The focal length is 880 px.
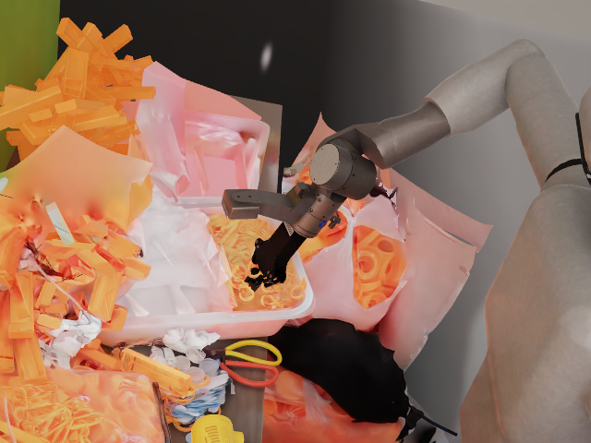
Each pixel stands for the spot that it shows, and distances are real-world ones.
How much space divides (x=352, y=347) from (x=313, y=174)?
408 millimetres

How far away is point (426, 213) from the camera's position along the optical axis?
180.8 cm

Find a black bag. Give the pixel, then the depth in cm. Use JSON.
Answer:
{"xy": [371, 379], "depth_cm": 156.4}

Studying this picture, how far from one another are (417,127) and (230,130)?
554 millimetres

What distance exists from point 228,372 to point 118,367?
17.4cm

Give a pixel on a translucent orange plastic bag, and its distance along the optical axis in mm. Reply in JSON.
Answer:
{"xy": [21, 427], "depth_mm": 1049}

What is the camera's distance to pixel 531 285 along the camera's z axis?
0.949m

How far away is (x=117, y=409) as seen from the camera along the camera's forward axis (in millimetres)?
1188

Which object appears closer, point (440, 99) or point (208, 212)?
point (440, 99)

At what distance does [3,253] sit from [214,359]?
37.9cm

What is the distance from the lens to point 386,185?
1.846 m

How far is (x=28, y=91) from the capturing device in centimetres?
129.8

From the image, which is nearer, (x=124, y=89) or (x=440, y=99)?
(x=440, y=99)

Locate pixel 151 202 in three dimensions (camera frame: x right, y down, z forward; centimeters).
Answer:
(-24.3, -3.2, 149.5)

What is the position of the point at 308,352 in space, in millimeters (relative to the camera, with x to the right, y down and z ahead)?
(24, 234, 1587)

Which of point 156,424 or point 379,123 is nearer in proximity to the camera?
point 156,424

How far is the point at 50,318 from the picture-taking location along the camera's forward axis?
118.4 centimetres

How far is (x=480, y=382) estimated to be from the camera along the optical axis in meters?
1.112

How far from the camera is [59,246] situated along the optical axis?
1.204m
